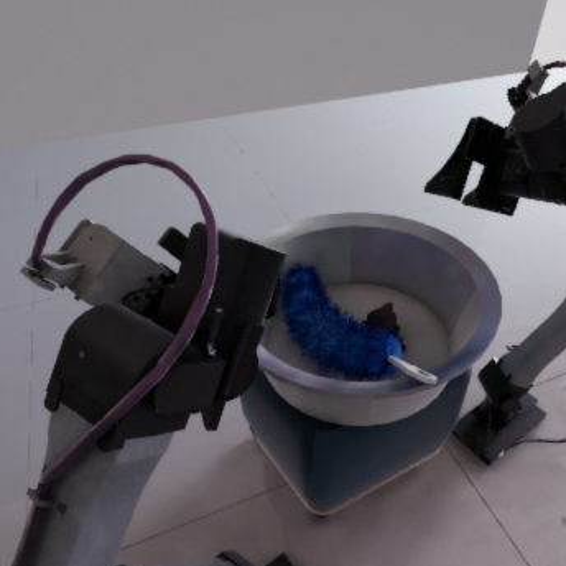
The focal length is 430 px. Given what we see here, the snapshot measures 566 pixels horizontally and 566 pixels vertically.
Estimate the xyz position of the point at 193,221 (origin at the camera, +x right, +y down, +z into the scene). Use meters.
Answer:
(-0.291, -0.187, 1.620)

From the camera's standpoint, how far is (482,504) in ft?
2.350

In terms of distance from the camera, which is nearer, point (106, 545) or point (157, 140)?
point (106, 545)

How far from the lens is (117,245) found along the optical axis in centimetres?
37.2

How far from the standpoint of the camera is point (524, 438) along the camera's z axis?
32.10 inches

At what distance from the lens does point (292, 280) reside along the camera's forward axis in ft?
2.291

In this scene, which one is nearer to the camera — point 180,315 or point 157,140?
point 180,315

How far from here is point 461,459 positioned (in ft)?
2.606

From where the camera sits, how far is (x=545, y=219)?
1470 millimetres

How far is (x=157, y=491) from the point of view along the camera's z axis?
0.822 meters

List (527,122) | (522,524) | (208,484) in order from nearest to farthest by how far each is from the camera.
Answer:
(527,122), (522,524), (208,484)

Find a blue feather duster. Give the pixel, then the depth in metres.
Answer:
(362, 352), 0.537 metres

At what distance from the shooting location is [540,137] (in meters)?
0.473

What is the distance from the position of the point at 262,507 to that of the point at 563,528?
560mm

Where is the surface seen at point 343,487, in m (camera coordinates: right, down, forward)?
(0.095, 0.326, 0.633)

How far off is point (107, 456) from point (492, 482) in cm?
76.5

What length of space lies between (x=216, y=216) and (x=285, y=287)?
97.5 centimetres

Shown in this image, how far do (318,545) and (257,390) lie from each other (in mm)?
320
